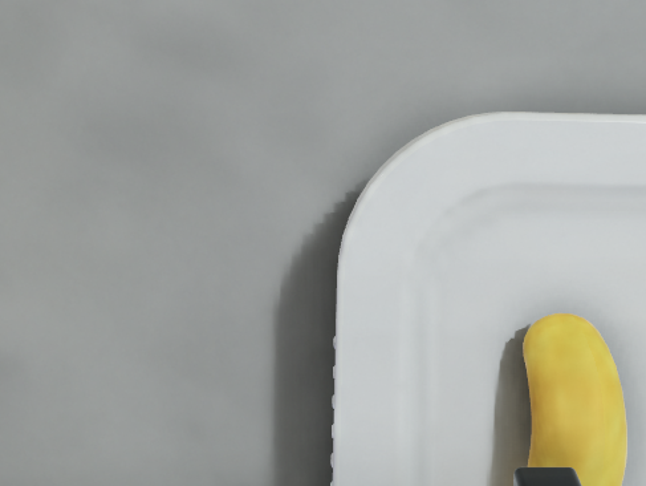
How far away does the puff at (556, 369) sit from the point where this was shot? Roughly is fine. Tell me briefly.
Roughly 8 inches from the viewpoint.
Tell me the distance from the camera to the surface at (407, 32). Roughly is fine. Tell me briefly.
Roughly 10 inches.
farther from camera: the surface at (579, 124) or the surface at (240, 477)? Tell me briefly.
The surface at (240, 477), I'd say.
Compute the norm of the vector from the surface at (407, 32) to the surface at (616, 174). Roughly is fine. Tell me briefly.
Somewhere around 2 inches.
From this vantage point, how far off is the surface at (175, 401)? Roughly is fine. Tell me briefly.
Maybe 10 inches.
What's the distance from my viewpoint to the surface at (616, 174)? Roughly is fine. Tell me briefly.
Depth: 8 inches.
